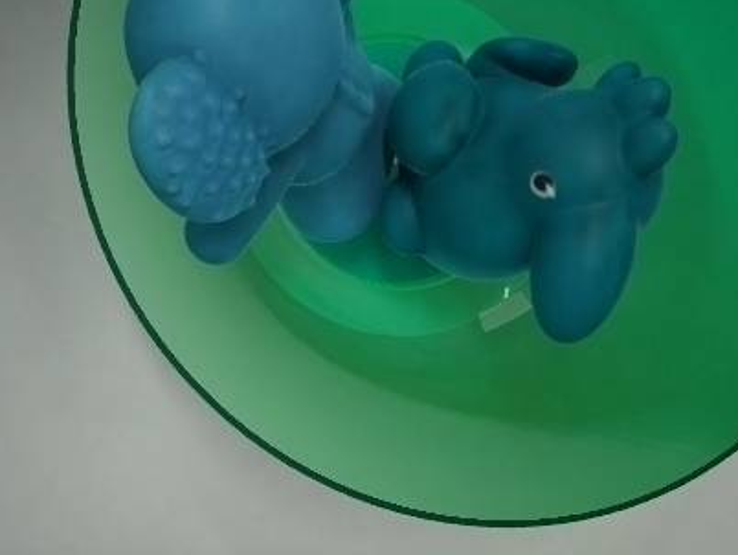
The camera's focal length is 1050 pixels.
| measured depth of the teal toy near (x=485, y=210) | 8.4 inches |
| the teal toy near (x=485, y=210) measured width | 2.3 inches |
